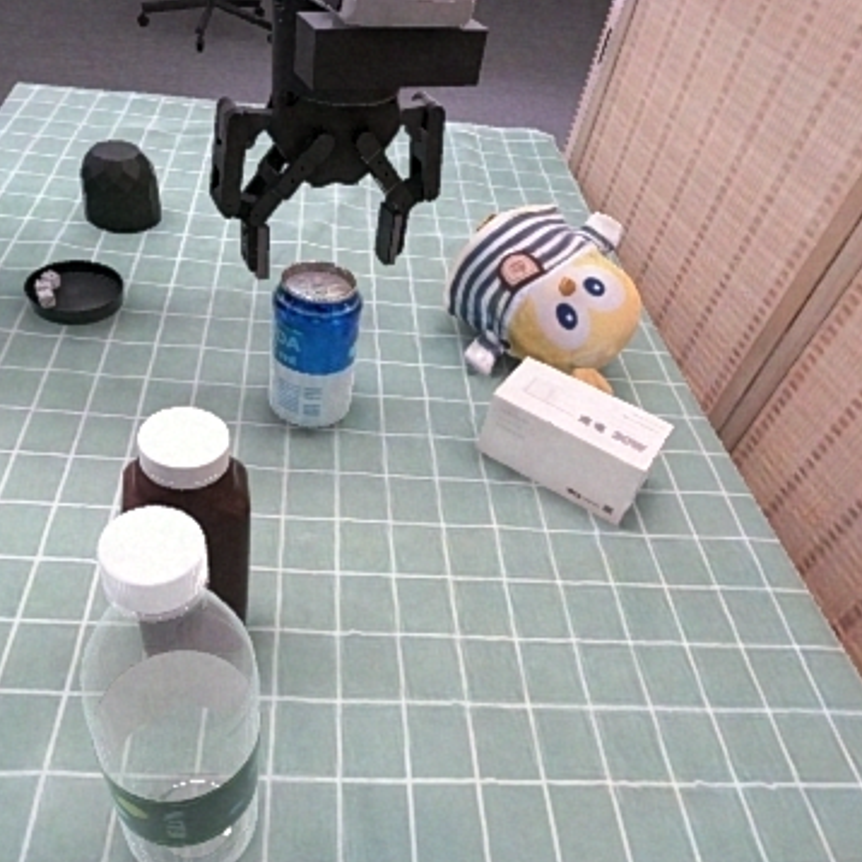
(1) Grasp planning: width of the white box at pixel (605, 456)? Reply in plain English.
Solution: Close to 0.083 meters.
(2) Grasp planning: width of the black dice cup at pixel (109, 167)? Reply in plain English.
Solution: Close to 0.074 meters.
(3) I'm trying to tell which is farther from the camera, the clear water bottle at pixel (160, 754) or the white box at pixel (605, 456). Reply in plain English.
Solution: The more distant is the white box.
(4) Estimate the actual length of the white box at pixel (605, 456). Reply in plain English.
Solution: 0.124 meters, roughly.
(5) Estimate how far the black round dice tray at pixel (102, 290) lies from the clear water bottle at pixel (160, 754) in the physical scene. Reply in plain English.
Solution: It's about 0.539 meters.
